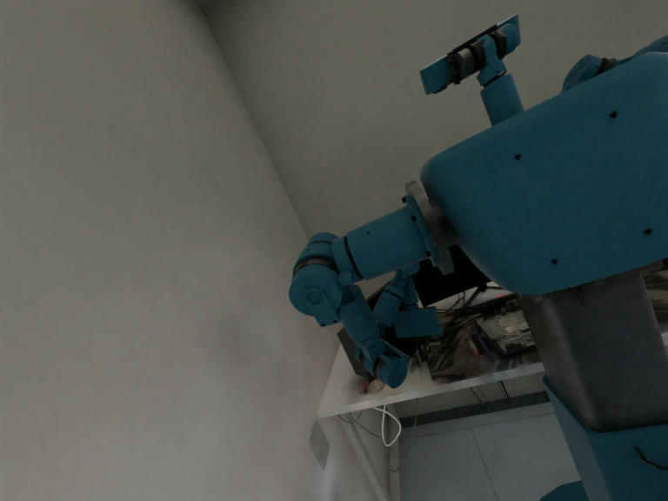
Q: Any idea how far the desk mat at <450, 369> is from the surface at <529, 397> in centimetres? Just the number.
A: 96.4
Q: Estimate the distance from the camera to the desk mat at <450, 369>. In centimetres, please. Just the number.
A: 75.6
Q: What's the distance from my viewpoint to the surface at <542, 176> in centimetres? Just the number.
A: 30.5
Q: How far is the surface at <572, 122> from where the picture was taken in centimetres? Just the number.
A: 28.8
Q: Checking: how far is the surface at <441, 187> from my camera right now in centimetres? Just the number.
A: 36.0
